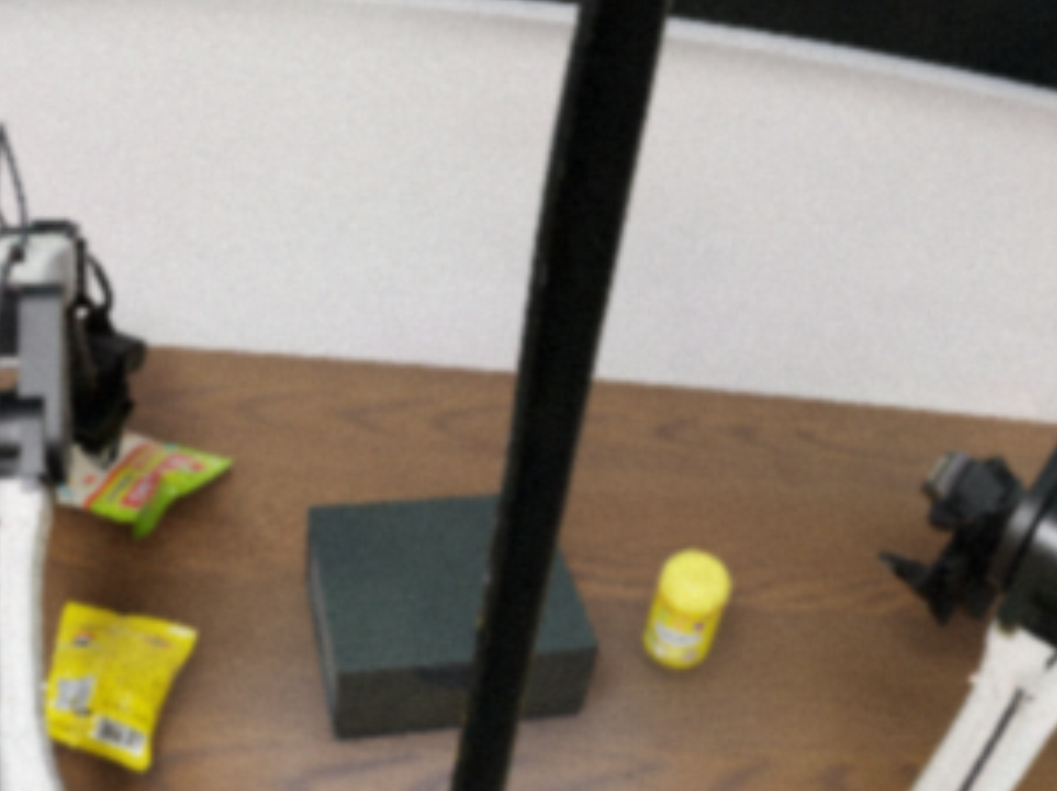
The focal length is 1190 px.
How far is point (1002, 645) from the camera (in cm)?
56.8
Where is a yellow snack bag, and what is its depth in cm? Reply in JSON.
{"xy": [110, 680], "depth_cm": 85.0}
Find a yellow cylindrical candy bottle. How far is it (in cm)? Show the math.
Location: (670, 628)
Edge pixels: (668, 665), (705, 553)
Size in the image = √((705 - 668)² + (665 - 553)²) = 118 px
Real size ≈ 10.2 cm
Distance = focal length × real size / size in the image = 1190 × 10.2 / 118 = 102.9 cm
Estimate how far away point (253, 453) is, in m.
1.15
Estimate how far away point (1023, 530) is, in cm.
54.5
